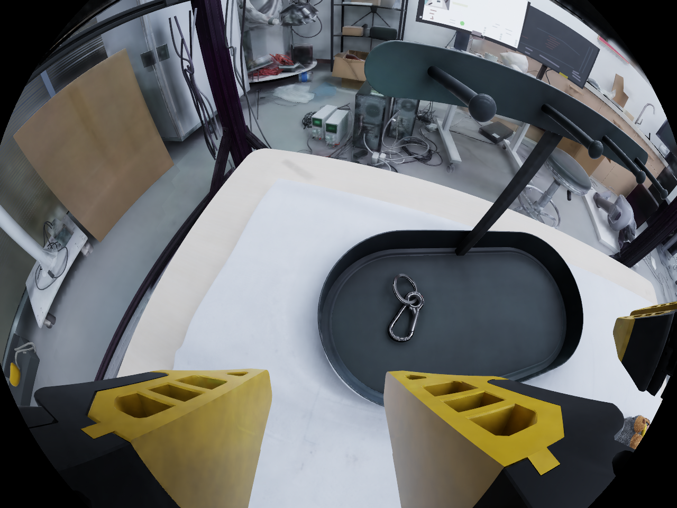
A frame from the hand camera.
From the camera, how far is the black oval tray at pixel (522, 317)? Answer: ~0.201 m
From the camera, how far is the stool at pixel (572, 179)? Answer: ~0.679 m
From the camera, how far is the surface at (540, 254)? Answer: ~0.232 m
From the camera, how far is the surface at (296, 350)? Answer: ~0.193 m
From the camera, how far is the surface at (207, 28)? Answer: ~0.528 m
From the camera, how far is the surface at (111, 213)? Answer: ~1.013 m
